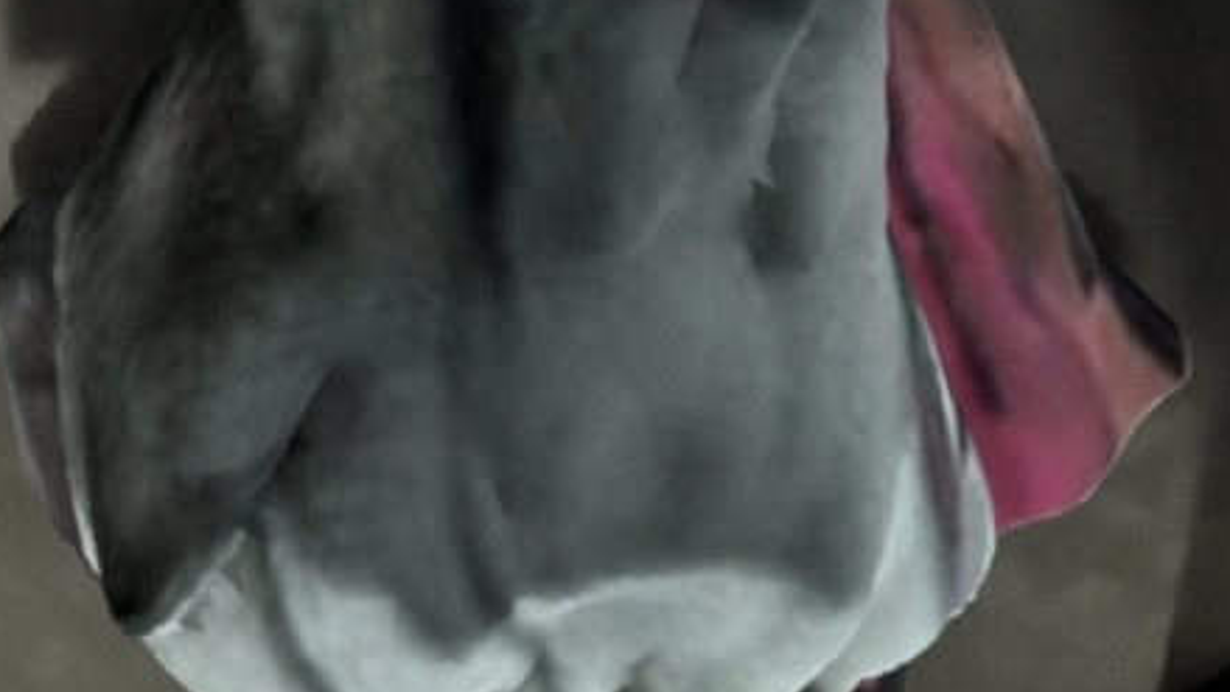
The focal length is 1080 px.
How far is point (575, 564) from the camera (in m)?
0.112
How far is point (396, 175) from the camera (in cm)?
9.7
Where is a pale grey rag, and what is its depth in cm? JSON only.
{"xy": [396, 217], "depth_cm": 9.9}
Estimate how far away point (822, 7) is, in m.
0.107
